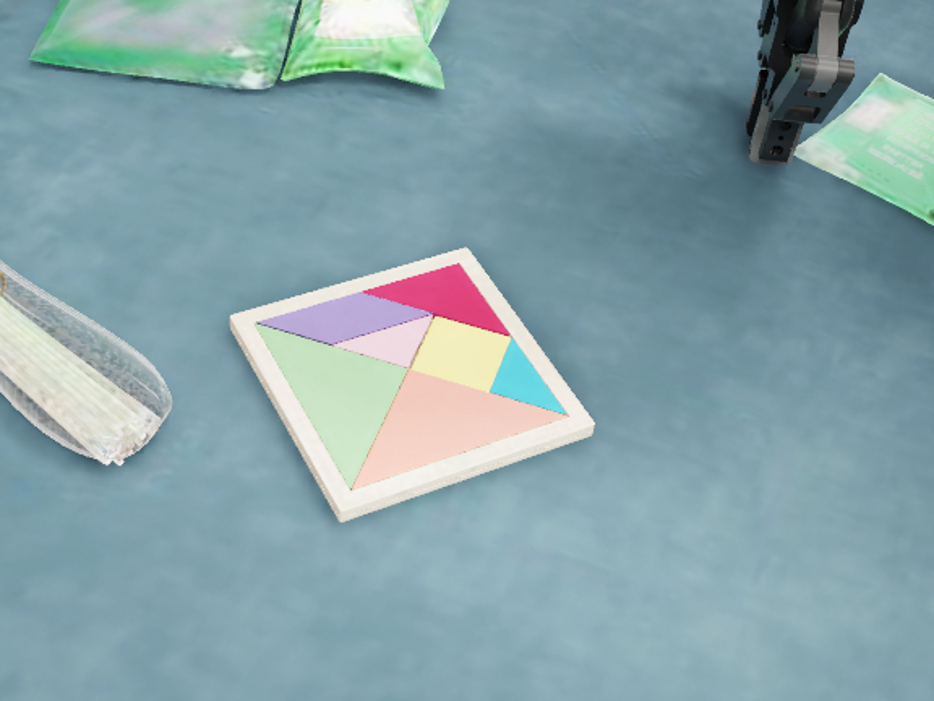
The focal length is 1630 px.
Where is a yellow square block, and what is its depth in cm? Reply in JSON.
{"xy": [454, 362], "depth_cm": 70.5}
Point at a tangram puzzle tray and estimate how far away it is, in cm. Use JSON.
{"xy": [466, 464], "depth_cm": 66.6}
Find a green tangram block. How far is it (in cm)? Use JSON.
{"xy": [325, 375], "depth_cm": 69.4}
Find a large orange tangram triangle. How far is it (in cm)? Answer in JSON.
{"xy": [401, 443], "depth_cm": 67.1}
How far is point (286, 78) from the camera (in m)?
0.834
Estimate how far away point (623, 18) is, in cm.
90.8
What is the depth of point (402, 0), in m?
0.859
